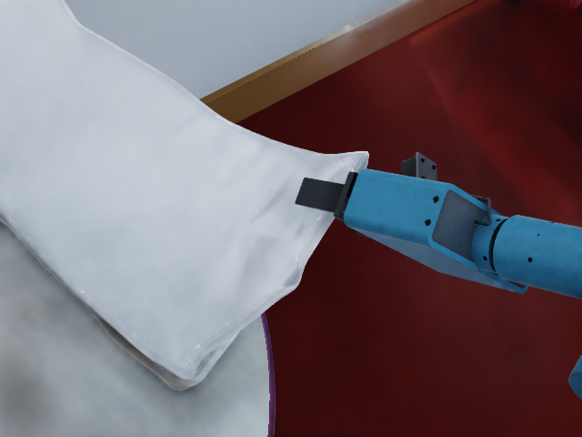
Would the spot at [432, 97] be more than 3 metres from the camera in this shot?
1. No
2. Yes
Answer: 1.
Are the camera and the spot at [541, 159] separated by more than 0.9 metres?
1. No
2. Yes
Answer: 2.
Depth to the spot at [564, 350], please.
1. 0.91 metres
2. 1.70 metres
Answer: 2.
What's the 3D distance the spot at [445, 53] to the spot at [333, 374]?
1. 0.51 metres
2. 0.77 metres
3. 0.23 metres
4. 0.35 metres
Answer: 2.
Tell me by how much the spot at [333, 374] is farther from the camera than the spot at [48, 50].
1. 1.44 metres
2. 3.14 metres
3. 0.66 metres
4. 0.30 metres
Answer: 3.
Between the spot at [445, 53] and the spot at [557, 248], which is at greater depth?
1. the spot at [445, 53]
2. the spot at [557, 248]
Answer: 1.
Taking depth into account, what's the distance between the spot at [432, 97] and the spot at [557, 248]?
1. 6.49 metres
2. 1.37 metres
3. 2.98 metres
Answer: 2.
